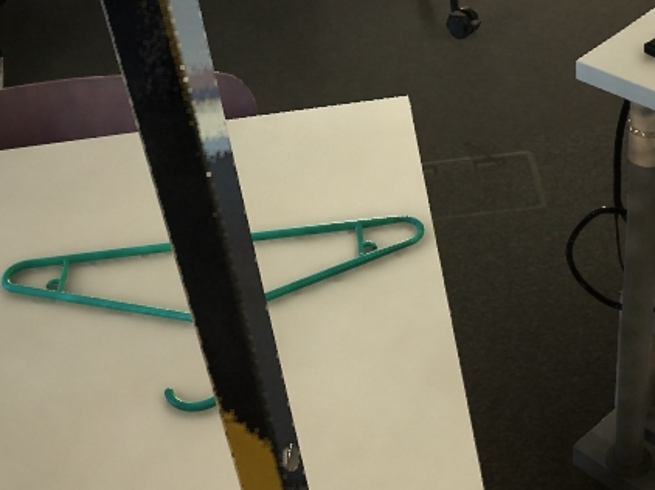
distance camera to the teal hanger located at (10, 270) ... 113.6cm
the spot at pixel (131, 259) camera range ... 113.7cm
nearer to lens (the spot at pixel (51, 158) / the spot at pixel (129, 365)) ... The spot at pixel (129, 365)
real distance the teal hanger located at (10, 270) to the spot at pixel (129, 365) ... 19.9cm
